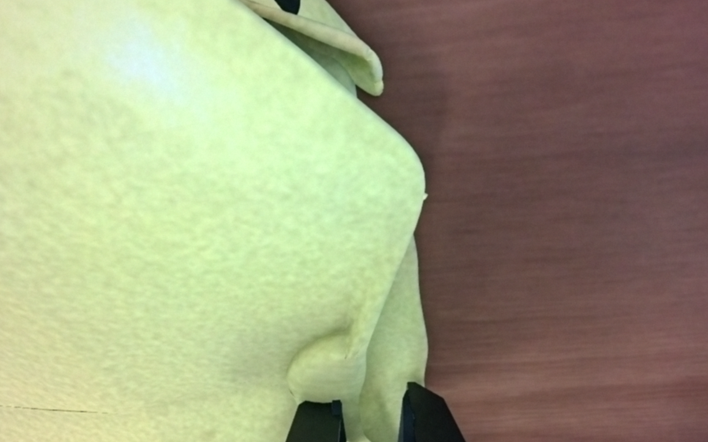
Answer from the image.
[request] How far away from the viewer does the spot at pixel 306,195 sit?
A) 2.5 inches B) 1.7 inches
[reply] A) 2.5 inches
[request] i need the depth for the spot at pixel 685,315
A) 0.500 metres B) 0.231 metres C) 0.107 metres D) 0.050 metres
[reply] C) 0.107 metres
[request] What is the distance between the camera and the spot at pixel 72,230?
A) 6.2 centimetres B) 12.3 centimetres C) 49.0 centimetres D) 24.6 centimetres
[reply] A) 6.2 centimetres
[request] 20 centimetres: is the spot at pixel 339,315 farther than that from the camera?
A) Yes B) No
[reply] B) No
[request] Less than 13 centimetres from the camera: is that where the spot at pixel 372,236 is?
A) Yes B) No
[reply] A) Yes
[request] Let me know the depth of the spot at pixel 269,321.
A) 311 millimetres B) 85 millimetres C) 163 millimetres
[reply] B) 85 millimetres
